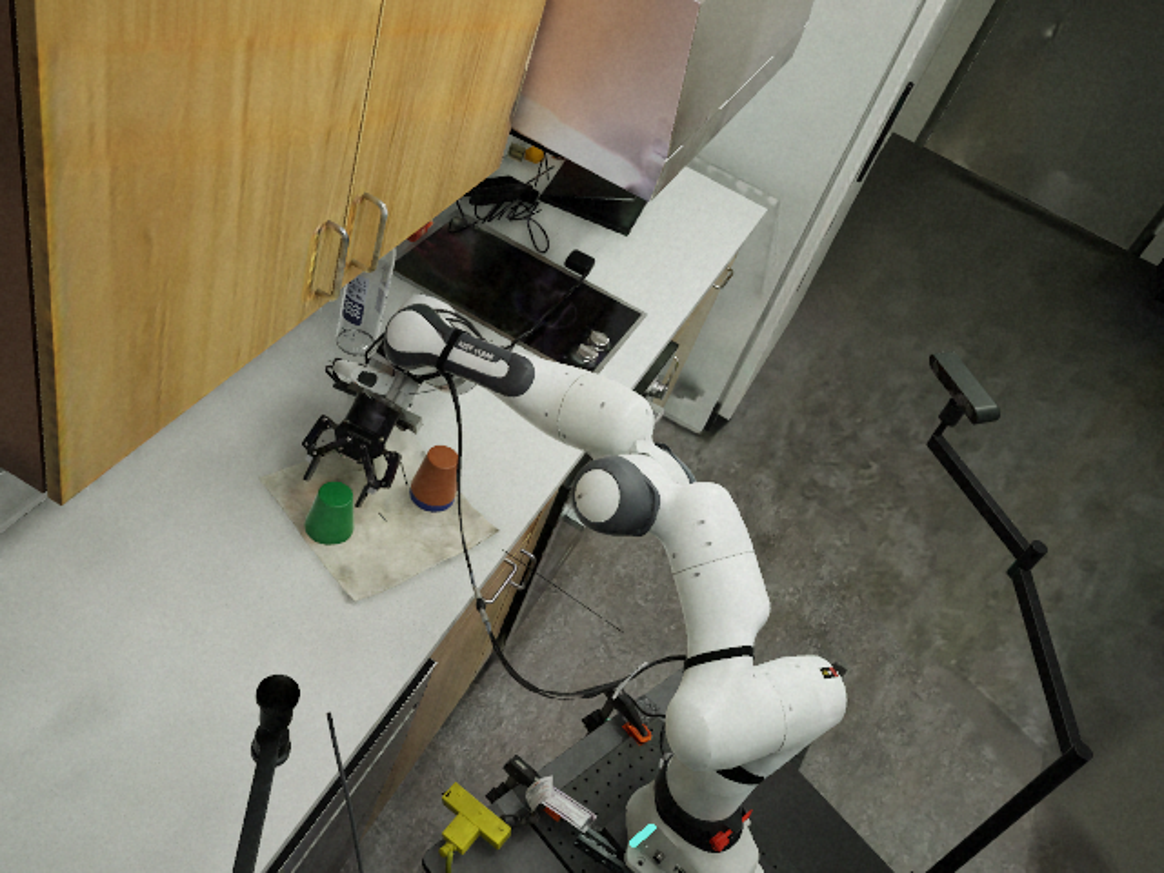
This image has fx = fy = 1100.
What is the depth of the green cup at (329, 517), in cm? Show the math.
Physical span: about 10.1 cm
Edges: (329, 482), (329, 545)
Span in pixels = 545 - 482 = 63 px
Depth = focal length * physical span / span in pixels = 1100 * 10.1 / 63 = 176.3 cm
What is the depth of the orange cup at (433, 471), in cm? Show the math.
Physical span: about 10.1 cm
Edges: (432, 505), (435, 445)
Span in pixels = sqrt((435 - 432)^2 + (505 - 445)^2) = 60 px
Depth = focal length * physical span / span in pixels = 1100 * 10.1 / 60 = 185.2 cm
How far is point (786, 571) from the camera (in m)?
3.22
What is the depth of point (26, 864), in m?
1.29
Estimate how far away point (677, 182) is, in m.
2.86
